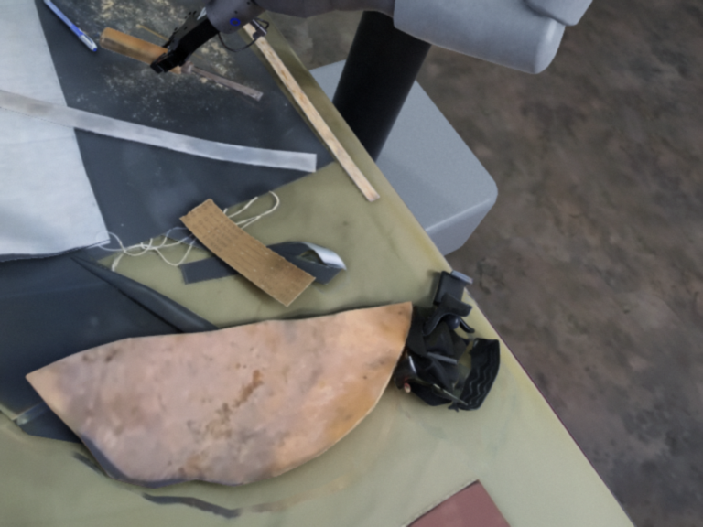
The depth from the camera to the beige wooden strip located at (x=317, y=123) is 115.4 cm.
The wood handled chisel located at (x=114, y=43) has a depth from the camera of 106.4 cm.
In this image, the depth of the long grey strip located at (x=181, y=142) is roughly 109.6 cm.
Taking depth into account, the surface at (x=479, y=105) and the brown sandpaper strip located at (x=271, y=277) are 124.6 cm apart.
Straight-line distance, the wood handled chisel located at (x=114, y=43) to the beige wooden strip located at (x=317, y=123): 32.4 cm.
